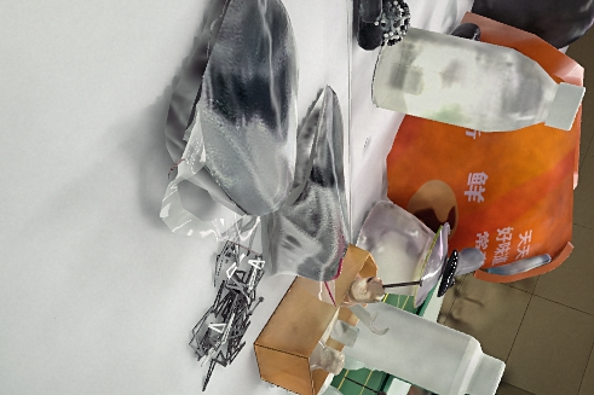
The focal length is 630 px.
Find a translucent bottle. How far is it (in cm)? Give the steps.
Position in the image: (492, 86)
Endpoints: (376, 63), (552, 102)
Size in pixels = √((552 - 376)² + (102 - 63)²) = 180 px
Physical size ≈ 14.1 cm
Distance = focal length · physical size / size in pixels = 630 · 14.1 / 180 = 49.4 cm
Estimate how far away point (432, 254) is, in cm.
64.4
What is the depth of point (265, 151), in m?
0.28
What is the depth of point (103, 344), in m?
0.28
